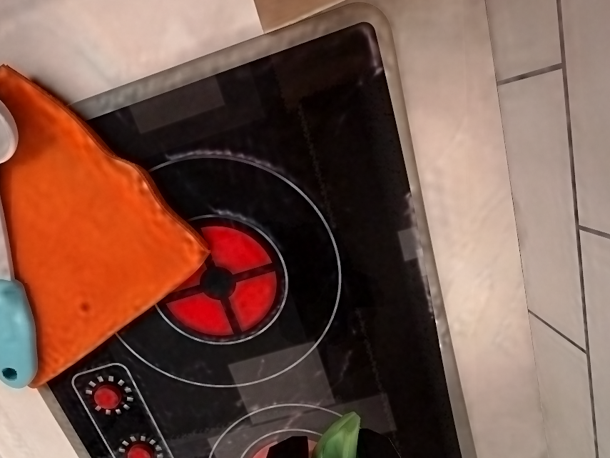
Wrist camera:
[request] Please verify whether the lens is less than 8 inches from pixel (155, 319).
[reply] Yep
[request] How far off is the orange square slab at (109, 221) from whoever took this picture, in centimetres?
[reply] About 14.1 centimetres.
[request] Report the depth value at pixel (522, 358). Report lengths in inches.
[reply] Approximately 6.8 inches.
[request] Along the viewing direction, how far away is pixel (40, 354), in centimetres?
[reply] It's 15.4 centimetres away.
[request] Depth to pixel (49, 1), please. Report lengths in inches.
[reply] About 5.3 inches from the camera.
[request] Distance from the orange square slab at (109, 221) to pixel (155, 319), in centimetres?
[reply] Just about 4.8 centimetres.
